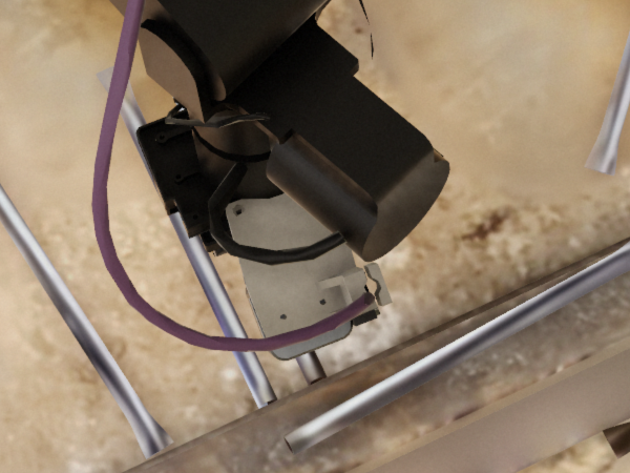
> Please determine whether the spot at (150, 438) is closer to the camera than the spot at (259, 43). Reply YES or NO.
NO.
> So how far away from us is the spot at (305, 70) in this picture in inches? A rough figure will do.
38
> Find the depth of the spot at (343, 286). Give it in inches. A rough figure will do.
41
> The spot at (482, 360) is how far from the spot at (150, 438) in inches? A rough figure will do.
8
